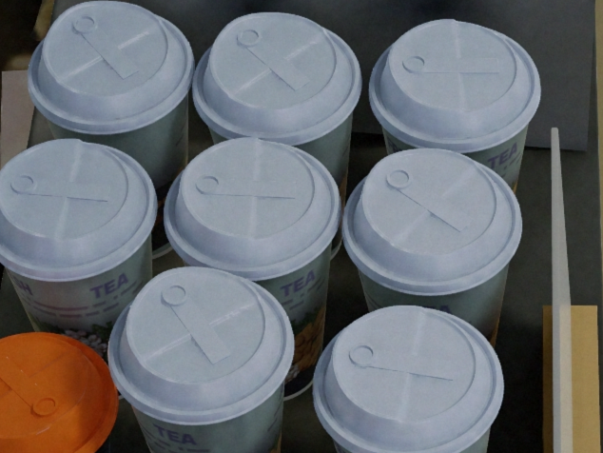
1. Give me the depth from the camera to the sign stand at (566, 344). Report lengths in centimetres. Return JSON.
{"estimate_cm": 123}
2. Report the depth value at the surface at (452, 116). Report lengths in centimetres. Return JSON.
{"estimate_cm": 126}
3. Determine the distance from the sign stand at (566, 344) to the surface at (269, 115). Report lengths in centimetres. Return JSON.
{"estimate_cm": 20}
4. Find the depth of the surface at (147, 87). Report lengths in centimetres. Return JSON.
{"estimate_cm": 129}
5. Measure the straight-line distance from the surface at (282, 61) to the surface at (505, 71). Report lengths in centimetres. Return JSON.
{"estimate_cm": 12}
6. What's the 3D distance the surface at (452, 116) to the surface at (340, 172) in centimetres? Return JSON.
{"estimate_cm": 10}
